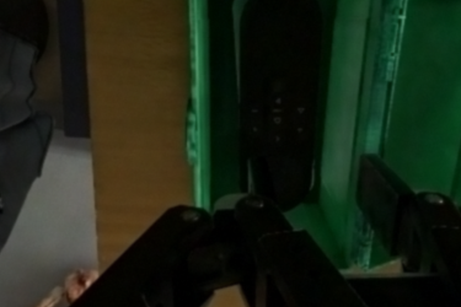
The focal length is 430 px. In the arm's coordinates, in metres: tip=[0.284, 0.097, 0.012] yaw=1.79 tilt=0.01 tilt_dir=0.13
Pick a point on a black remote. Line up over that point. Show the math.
Black remote: at (273, 86)
Spot straight below the gripper: (291, 134)
Gap right in the image ≈ -0.009 m
Gap up in the image ≈ 0.025 m
Image right, in the arm's axes = (cos(yaw), sin(yaw)) = (cos(1.79), sin(1.79)) = (-0.217, 0.976)
Image up, in the arm's axes = (-sin(yaw), cos(yaw)) = (-0.976, -0.217)
Move = gap right · image right + gap up · image up = -0.009 · (-0.217, 0.976) + 0.025 · (-0.976, -0.217) = (-0.022, -0.014) m
Goal = tip + move = (0.284, 0.097) + (-0.022, -0.014) = (0.262, 0.083) m
Length of the move = √((-0.022)² + (-0.014)²) = 0.026 m
Lined up before moving (within 0.02 m)? 0.026 ≥ 0.02, so no
